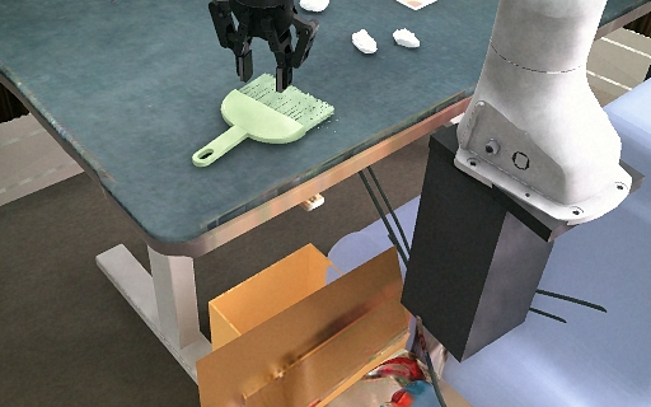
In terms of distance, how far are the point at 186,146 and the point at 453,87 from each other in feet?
1.274

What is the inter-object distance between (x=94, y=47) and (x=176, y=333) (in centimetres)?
63.7

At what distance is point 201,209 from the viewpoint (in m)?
0.851

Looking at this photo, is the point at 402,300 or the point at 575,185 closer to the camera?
the point at 575,185

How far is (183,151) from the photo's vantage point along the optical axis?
3.027ft

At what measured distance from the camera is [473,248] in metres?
0.987

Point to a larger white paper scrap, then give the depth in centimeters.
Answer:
(360, 40), 110.8 centimeters

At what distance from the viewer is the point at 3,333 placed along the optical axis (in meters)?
1.563

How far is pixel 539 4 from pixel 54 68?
656 millimetres

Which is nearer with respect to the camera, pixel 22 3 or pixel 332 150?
pixel 332 150

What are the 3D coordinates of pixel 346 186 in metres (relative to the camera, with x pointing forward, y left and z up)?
(1.958, -0.055, 0.045)

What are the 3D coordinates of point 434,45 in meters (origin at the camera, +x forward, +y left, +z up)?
(1.138, -0.166, 0.241)

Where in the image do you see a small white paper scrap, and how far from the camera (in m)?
(401,38), 1.122 m

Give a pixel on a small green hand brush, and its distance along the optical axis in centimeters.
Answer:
[243,115], 96.2 centimeters

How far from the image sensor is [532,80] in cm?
82.6

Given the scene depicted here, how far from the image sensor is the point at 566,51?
2.628 ft

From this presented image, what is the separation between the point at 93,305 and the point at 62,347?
0.118 m

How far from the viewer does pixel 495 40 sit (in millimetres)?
842

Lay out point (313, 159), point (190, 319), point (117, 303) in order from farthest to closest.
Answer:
1. point (117, 303)
2. point (190, 319)
3. point (313, 159)

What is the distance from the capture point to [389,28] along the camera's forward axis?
116.7 centimetres
